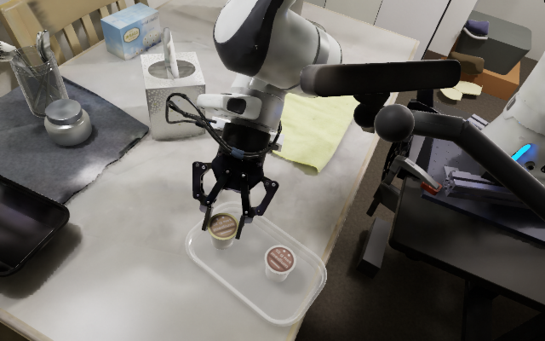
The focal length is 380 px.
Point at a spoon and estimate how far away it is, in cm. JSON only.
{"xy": [43, 51], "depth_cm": 70.8}
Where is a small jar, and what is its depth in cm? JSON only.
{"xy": [70, 131], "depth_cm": 71.8}
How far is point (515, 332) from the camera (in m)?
1.024
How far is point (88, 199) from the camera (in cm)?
68.0
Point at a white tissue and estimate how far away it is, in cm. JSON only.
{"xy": [167, 32], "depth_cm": 71.2}
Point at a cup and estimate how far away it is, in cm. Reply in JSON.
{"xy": [217, 225], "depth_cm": 60.5}
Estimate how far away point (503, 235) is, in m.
0.779
